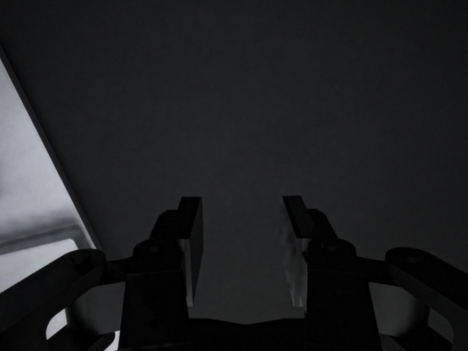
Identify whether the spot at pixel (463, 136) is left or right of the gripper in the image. Right.
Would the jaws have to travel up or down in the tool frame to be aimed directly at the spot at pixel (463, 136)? Up.
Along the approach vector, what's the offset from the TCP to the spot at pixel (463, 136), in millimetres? About 91 millimetres.
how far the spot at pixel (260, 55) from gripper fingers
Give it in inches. About 4.1 inches.
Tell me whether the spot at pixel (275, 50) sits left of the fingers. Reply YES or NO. NO.
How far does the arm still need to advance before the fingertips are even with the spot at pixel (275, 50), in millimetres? About 90 millimetres.
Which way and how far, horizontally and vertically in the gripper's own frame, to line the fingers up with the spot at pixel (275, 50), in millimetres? Right 17 millimetres, up 56 millimetres.
